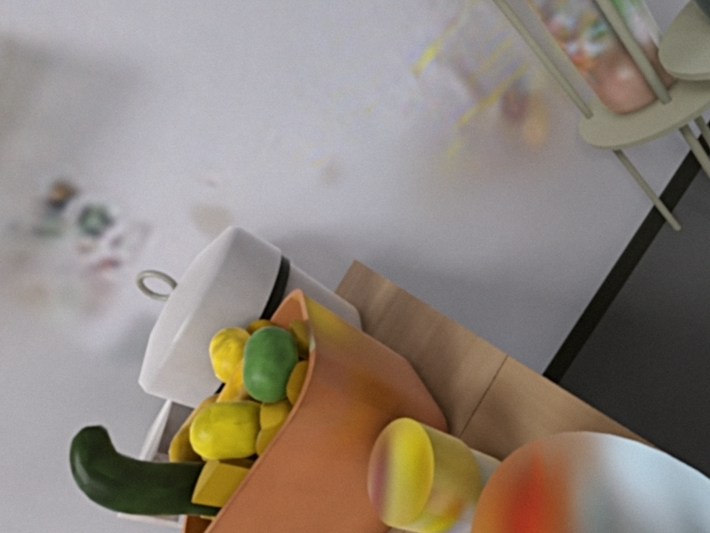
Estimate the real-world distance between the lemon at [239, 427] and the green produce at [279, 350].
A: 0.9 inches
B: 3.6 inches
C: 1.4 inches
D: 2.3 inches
D
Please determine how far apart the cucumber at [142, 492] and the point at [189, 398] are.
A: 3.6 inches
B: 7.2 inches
B
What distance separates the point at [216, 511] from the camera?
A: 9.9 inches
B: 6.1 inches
A
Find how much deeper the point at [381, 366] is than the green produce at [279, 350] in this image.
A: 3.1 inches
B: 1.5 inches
A
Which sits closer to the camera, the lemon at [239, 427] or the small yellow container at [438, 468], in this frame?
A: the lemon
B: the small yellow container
B
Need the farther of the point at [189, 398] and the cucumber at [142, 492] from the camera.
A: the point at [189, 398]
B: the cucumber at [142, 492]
A
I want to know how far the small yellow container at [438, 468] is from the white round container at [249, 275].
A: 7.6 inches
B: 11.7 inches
B
